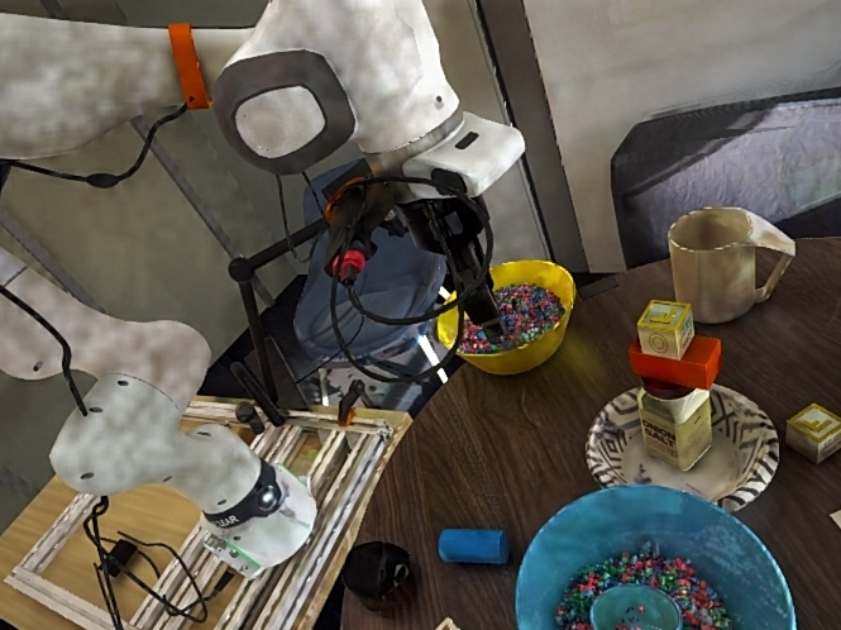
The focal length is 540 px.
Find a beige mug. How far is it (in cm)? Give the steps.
Pixel: (701, 280)
Edges: (726, 206), (741, 315)
Size in pixels = sqrt((741 - 726)**2 + (315 - 206)**2) = 110 px
Actual size ~ 11.6 cm
Distance from the camera = focal length * actual size / size in pixels = 540 * 11.6 / 110 = 56.9 cm
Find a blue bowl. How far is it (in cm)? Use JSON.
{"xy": [746, 595], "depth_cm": 37.6}
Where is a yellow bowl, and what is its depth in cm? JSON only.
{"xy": [520, 356], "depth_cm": 60.9}
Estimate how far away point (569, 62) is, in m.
1.800
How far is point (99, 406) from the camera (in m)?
0.634
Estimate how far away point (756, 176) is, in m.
1.423
